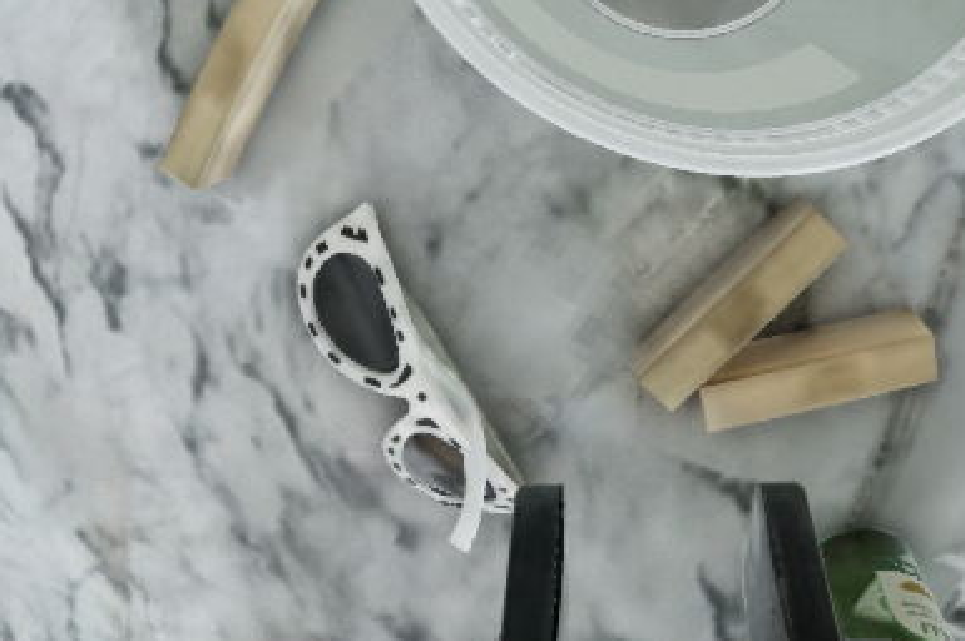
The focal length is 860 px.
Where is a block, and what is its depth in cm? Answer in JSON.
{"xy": [788, 274], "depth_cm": 24.3}
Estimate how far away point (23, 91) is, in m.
0.25
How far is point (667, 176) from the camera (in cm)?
25.9
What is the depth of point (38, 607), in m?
0.34
